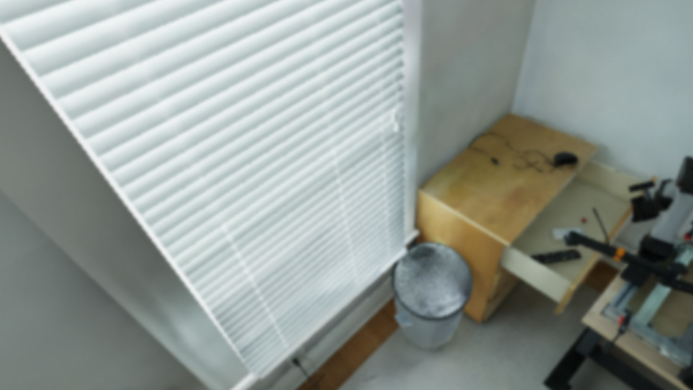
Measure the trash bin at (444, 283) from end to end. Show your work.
True size ≈ 52.1 cm
Opposite edges: (407, 336), (447, 246)
Size in pixels = √((447 − 407)² + (336 − 246)²) = 98 px
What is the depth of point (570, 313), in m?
2.06
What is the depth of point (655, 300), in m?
1.32
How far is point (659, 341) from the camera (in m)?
1.22
